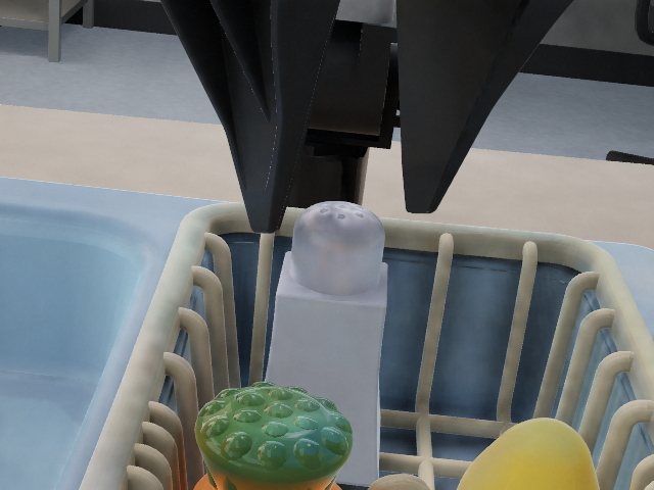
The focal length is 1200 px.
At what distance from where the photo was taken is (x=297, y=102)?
282 mm

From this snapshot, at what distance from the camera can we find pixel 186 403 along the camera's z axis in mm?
283

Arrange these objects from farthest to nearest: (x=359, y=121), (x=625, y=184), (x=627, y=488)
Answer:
(x=625, y=184) > (x=359, y=121) > (x=627, y=488)

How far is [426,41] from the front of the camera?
328 millimetres

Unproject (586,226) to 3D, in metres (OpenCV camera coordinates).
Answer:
(0.169, -0.012, 0.785)

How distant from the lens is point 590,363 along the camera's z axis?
0.344m

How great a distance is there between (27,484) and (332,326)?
9.6 cm

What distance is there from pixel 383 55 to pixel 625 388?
0.316m

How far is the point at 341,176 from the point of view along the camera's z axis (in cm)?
65.2

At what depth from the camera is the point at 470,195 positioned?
0.817m

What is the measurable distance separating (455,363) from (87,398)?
0.117 meters

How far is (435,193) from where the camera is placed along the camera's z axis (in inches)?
13.00

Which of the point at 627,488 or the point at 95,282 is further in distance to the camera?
the point at 95,282

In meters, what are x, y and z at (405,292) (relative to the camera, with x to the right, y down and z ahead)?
(0.024, 0.015, 0.377)

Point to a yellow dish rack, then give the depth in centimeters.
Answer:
(625, 336), 31.4 centimeters

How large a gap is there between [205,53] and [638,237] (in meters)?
0.522

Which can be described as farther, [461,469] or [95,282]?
[95,282]

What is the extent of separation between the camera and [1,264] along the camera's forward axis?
375mm
